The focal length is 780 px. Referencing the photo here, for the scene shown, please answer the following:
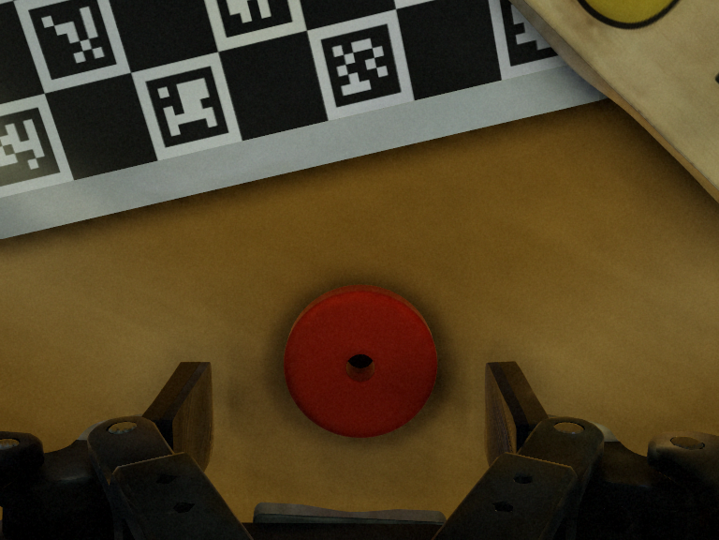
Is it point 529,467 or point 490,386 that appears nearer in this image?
point 529,467

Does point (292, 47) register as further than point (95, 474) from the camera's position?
Yes

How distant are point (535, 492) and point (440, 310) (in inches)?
3.46

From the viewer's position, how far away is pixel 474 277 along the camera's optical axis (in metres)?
0.19

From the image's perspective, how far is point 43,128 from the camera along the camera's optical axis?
175mm

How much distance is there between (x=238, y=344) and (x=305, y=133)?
0.06 m

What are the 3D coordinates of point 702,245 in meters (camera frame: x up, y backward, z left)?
(0.006, -0.189, -0.084)

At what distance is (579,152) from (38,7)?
0.13 meters

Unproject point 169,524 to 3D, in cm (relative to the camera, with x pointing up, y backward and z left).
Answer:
(-3.2, -9.9, 2.4)

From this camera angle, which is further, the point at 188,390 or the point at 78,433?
the point at 78,433

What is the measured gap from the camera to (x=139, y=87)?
0.17 meters

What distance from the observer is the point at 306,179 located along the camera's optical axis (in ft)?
0.61

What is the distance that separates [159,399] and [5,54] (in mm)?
83

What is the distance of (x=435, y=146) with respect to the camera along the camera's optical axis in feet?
0.60

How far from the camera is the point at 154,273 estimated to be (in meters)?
0.19

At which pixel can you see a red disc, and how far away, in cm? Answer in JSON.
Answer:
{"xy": [328, 402], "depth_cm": 18.7}

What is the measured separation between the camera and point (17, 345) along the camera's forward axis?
19.5cm

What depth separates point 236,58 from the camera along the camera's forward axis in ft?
0.56
